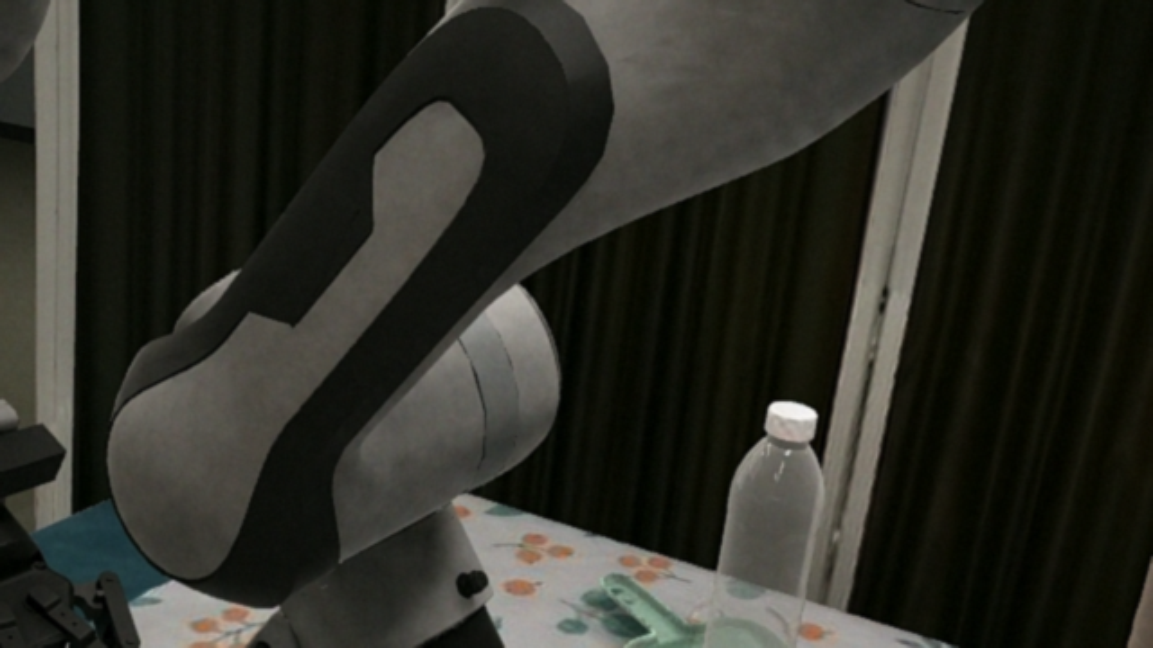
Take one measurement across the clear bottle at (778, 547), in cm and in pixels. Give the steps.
Physical size ≈ 5.6 cm
Edges: (722, 538), (813, 554)
Size in the image = √((813 - 722)² + (554 - 538)²) = 92 px
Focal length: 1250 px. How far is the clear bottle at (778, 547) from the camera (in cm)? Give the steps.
Distance = focal length · physical size / size in the image = 1250 · 5.6 / 92 = 76.1 cm
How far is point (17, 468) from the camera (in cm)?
71.0
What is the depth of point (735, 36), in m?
0.314
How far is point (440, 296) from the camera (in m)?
0.343
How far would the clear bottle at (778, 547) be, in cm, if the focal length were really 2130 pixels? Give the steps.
Distance = focal length · physical size / size in the image = 2130 · 5.6 / 92 = 129.7 cm
